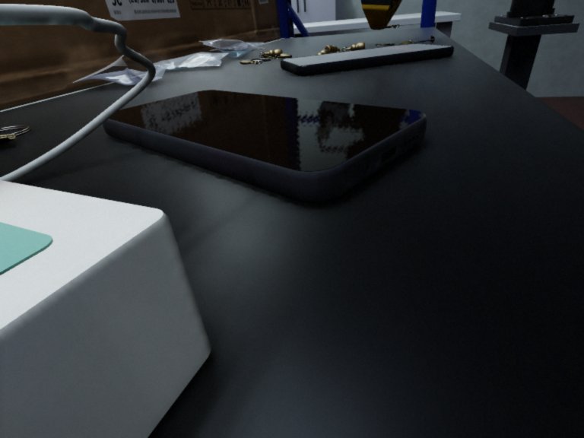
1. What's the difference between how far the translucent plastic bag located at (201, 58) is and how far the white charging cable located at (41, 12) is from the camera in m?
0.364 meters
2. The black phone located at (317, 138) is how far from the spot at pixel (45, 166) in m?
0.125 meters
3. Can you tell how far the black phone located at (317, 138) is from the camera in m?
0.113 meters
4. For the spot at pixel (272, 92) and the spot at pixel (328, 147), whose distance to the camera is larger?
the spot at pixel (272, 92)
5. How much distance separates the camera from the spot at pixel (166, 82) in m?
0.347 meters
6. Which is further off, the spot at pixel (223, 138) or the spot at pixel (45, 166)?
the spot at pixel (45, 166)
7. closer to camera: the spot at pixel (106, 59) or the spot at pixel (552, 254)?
the spot at pixel (552, 254)
